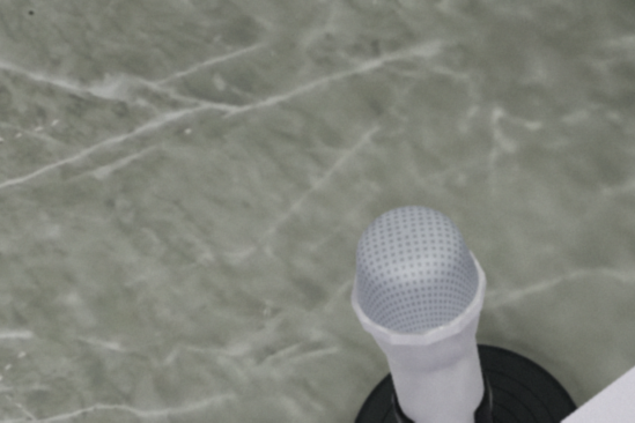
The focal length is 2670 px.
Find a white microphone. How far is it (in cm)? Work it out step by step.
Pixel: (407, 302)
Edges: (356, 312), (478, 316)
Size in pixels = √((478 − 356)² + (316 − 312)²) = 122 px
Real size ≈ 4.6 cm
Distance from the camera = focal length × real size / size in pixels = 2670 × 4.6 / 122 = 100.7 cm
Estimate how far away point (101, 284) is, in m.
1.30
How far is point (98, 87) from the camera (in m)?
1.34
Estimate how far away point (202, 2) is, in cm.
134.5
